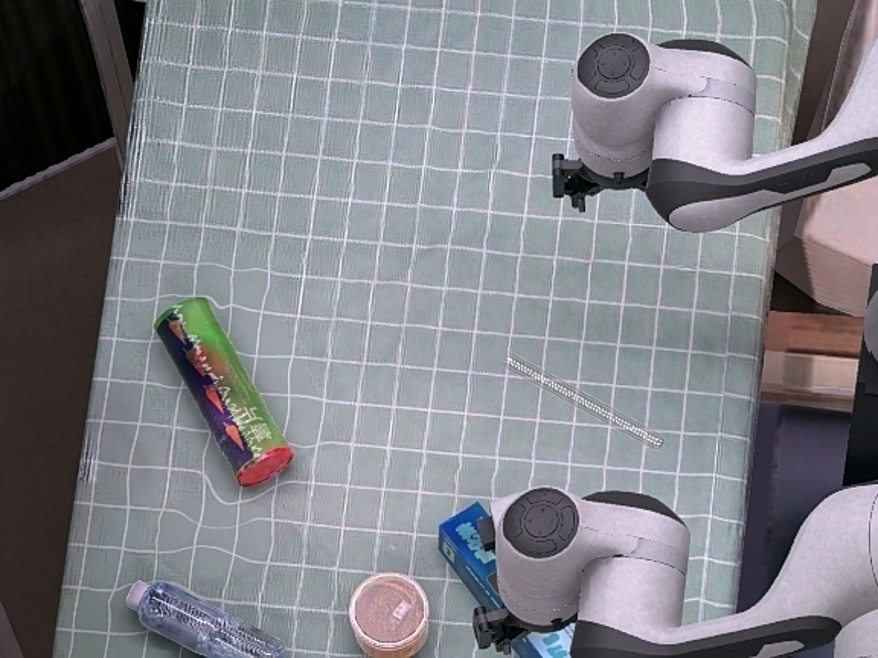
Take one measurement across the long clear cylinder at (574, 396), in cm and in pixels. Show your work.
True size ≈ 19.8 cm
Edge pixels: (504, 358), (664, 446)
Size in pixels = sqrt((664 - 504)^2 + (446 - 358)^2) = 183 px
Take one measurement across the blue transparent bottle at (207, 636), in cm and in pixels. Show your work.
True size ≈ 5.0 cm
Edge pixels: (199, 654), (221, 610)
Size in pixels = sqrt((221 - 199)^2 + (654 - 610)^2) = 49 px
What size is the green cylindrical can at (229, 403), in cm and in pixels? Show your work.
True size ≈ 21.2 cm
Edge pixels: (176, 304), (270, 478)
Size in pixels = sqrt((270 - 176)^2 + (478 - 304)^2) = 198 px
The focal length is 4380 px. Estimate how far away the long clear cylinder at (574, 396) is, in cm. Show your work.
Distance = focal length * true size / size in pixels = 4380 * 19.8 / 183 = 473.9 cm
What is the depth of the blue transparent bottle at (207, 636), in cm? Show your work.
Distance = focal length * true size / size in pixels = 4380 * 5.0 / 49 = 446.9 cm
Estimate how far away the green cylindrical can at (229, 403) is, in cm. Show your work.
Distance = focal length * true size / size in pixels = 4380 * 21.2 / 198 = 469.0 cm
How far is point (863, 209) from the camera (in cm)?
524.1
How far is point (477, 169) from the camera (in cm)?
480.4
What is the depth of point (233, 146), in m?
4.816
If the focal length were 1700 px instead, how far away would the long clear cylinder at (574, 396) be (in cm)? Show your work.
Distance = focal length * true size / size in pixels = 1700 * 19.8 / 183 = 183.9 cm
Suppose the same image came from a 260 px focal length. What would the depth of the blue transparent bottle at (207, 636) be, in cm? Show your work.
Distance = focal length * true size / size in pixels = 260 * 5.0 / 49 = 26.5 cm
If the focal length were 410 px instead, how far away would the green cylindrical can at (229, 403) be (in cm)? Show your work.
Distance = focal length * true size / size in pixels = 410 * 21.2 / 198 = 43.9 cm
